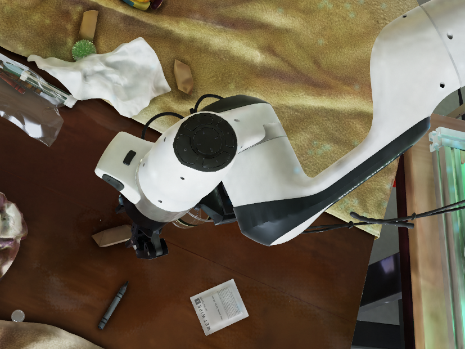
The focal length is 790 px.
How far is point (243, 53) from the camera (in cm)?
141.8
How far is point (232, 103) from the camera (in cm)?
95.0
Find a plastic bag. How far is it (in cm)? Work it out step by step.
Location: (3, 92)
Endpoints: (2, 117), (34, 71)
Span in pixels = √((34 − 2)² + (117 − 71)²) = 56 px
Actual span ≈ 8.7 cm
Distance = focal length × actual span ÷ span in pixels = 790 × 8.7 ÷ 56 = 122.7 cm
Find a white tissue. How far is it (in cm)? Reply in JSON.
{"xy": [126, 73], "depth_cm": 127.3}
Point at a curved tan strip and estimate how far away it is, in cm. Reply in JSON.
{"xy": [87, 16], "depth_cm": 130.2}
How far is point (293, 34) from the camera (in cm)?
148.7
